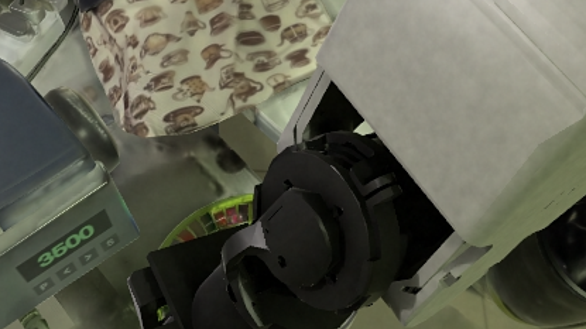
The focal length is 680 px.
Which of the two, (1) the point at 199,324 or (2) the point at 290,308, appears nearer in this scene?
(2) the point at 290,308

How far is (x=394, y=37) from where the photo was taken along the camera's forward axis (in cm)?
21.7

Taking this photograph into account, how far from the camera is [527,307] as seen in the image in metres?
1.228

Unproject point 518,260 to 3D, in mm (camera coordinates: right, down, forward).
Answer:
(389, 165, 1188)

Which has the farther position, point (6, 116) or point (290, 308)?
point (6, 116)

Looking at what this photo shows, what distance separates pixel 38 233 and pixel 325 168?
21.9 centimetres

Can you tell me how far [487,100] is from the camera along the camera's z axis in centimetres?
19.6

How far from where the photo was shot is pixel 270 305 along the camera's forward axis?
0.975 feet

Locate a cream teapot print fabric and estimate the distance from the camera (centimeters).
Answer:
(158, 67), 59.9 centimeters

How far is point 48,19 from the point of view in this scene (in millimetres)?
671

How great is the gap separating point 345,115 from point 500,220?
9.5 cm

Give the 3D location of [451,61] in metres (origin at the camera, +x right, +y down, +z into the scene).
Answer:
(0.047, -0.030, 0.203)

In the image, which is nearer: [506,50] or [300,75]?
[506,50]

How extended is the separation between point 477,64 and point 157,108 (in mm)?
426

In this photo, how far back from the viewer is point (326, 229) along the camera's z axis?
241 mm

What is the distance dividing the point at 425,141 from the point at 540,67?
4.4cm

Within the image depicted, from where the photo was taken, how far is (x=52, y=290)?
1.460ft

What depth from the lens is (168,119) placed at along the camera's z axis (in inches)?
22.99
